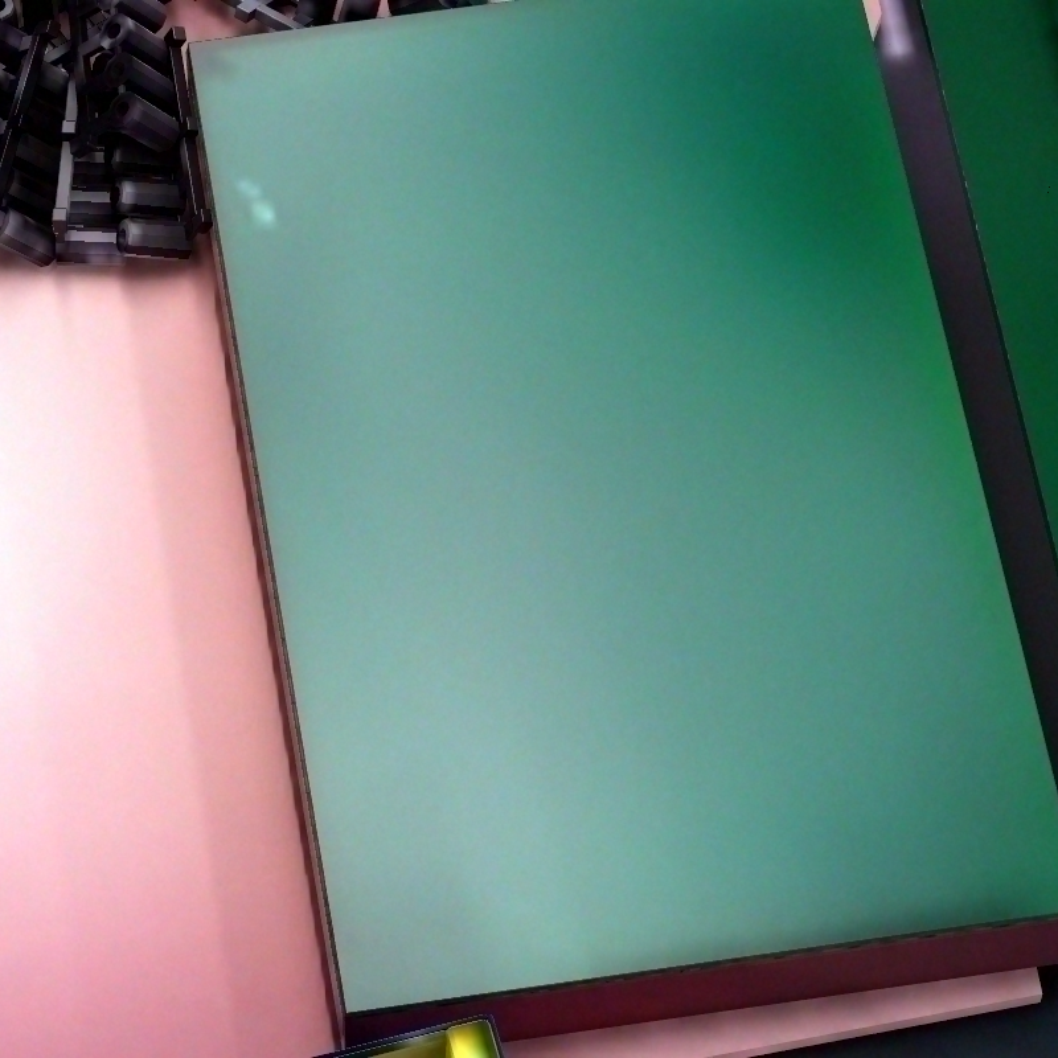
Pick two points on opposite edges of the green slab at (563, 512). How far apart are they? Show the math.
Real size ≈ 14.4 cm
Opposite edges: (263, 561), (972, 447)
Size in the image = √((972 - 263)² + (561 - 447)²) = 718 px
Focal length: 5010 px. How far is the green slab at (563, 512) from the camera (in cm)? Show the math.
Depth = focal length · real size / size in the image = 5010 · 14.4 / 718 = 100.5 cm
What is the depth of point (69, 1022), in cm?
97.1
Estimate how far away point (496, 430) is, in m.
1.008
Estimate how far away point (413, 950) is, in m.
0.951
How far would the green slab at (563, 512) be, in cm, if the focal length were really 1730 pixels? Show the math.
Depth = focal length · real size / size in the image = 1730 · 14.4 / 718 = 34.7 cm
